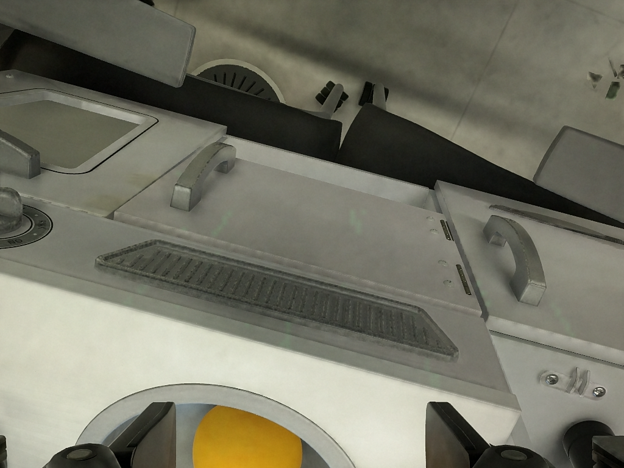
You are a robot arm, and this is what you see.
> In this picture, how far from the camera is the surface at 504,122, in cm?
around 103.4cm
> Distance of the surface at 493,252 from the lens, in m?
around 0.422m
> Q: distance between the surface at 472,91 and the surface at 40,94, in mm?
around 778mm
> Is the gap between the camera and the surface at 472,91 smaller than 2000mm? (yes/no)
yes
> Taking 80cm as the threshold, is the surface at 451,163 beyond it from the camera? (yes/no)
no
